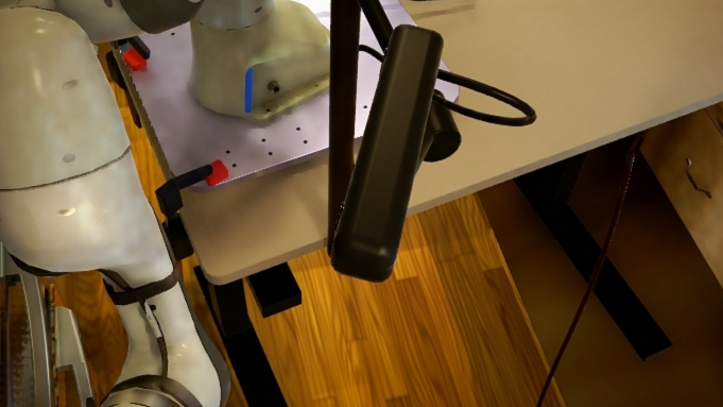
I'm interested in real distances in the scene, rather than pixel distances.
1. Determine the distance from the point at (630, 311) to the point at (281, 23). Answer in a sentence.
They're about 132.0 cm apart.
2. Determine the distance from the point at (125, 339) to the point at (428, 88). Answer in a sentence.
They're about 170.4 cm apart.
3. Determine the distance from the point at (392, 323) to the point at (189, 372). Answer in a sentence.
They're about 135.9 cm apart.
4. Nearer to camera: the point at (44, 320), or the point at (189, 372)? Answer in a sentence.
The point at (189, 372) is closest.
